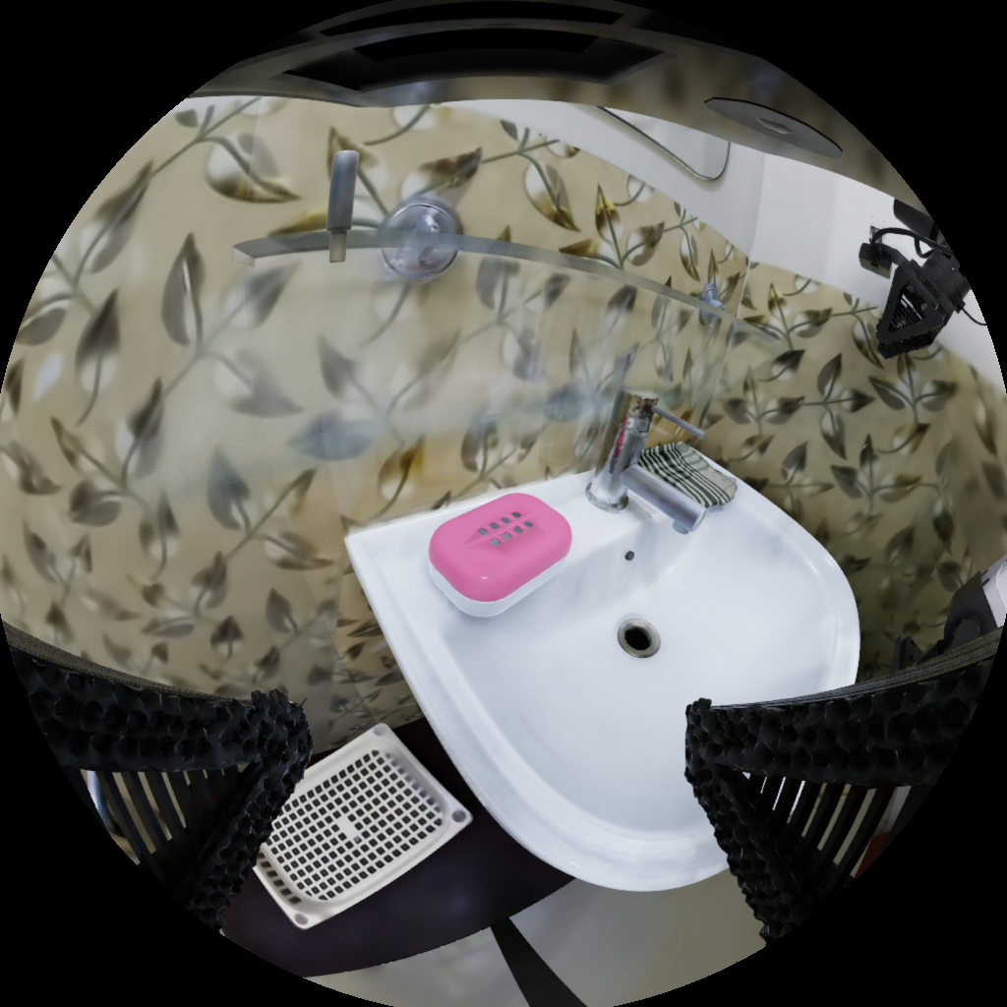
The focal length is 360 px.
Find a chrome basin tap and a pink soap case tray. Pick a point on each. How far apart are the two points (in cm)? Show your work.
Chrome basin tap: at (627, 410), depth ≈ 32.0 cm
Pink soap case tray: at (464, 556), depth ≈ 24.5 cm
Difference in the image plane ≈ 19.4 cm
Depth difference = 32.0 − 24.5 = 7.5 cm
Total distance = √(difference in the image plane² + depth difference²) = √(19.4² + 7.5²) = 20.8 cm
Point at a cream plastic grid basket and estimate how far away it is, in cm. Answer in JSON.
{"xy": [361, 788], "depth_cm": 32.4}
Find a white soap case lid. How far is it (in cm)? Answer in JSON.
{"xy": [495, 609], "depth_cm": 24.9}
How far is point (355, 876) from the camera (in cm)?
22.3
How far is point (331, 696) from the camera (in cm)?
43.1
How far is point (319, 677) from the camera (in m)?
0.390
